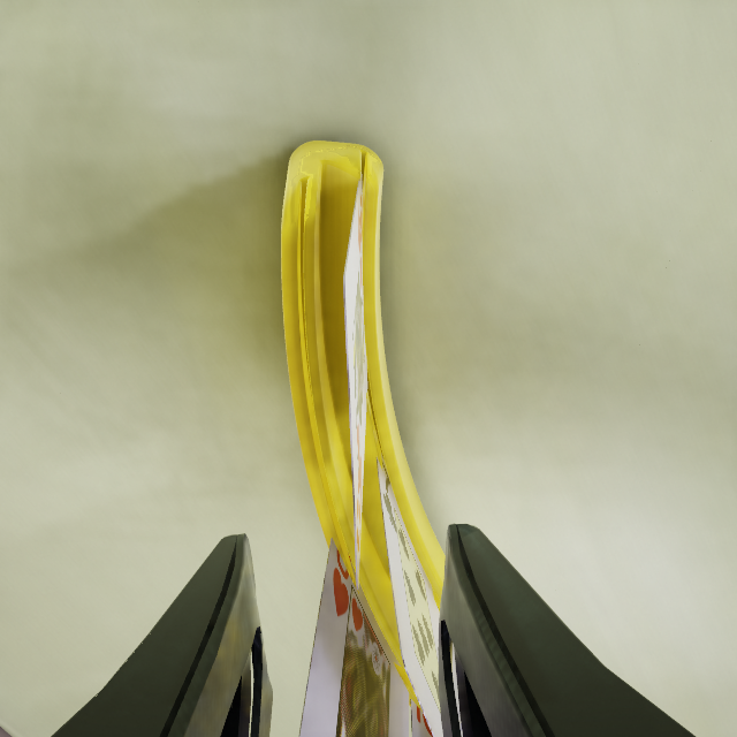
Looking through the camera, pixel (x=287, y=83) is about 0.19 m away.
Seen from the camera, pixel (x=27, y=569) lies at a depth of 0.25 m.
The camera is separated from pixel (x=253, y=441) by 0.23 m.
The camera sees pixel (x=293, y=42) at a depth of 0.18 m.
